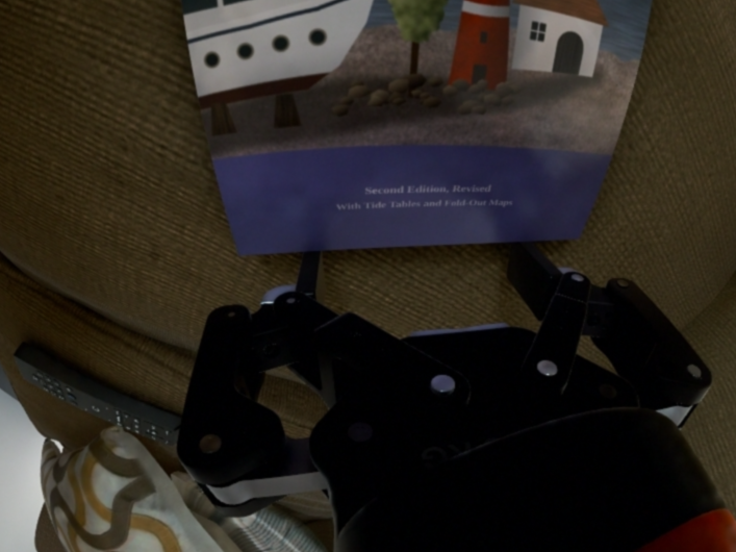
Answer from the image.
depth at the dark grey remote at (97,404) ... 23.8 centimetres
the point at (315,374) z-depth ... 11.4 centimetres
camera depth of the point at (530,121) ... 10.9 centimetres
